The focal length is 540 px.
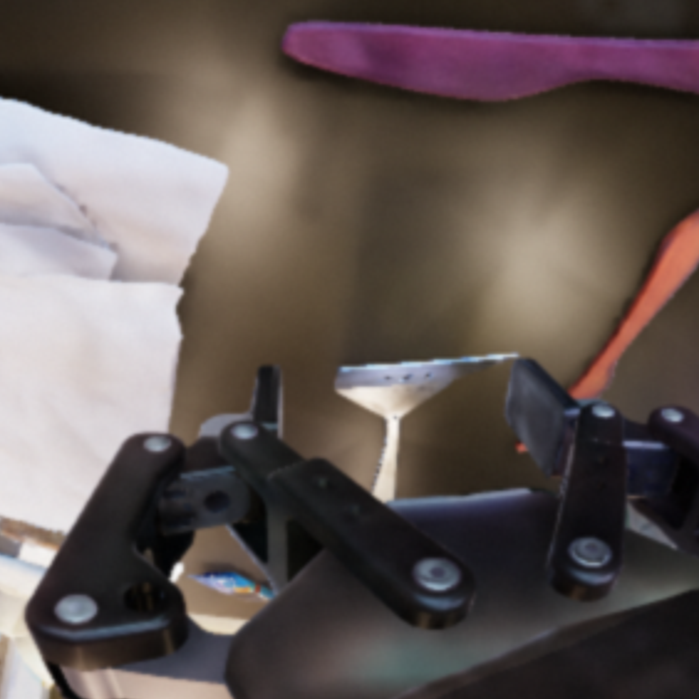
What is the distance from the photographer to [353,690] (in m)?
0.06

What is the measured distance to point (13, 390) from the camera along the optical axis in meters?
0.22

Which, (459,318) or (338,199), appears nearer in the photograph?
(338,199)

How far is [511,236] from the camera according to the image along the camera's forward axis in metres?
0.18

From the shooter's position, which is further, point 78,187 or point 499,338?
point 499,338

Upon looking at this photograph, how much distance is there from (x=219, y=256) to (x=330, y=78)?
0.08 meters

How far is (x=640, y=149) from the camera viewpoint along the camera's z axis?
0.517 ft

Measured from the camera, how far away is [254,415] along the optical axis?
129mm

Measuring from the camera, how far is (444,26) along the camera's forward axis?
12.3 centimetres

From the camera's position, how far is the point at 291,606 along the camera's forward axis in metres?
0.07

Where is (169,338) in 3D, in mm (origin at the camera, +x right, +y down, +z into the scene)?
(-64, -3, 187)

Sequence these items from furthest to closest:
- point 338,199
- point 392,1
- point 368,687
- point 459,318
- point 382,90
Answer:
point 459,318, point 338,199, point 382,90, point 392,1, point 368,687

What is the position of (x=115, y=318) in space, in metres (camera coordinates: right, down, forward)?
(-0.083, -0.009, 0.180)

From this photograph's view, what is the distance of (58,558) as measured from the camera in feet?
0.24

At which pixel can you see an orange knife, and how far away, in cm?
(687,241), 18.6 cm

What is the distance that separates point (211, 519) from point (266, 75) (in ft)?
0.37

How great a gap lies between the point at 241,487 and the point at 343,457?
20.1cm

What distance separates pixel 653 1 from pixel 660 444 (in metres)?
0.12
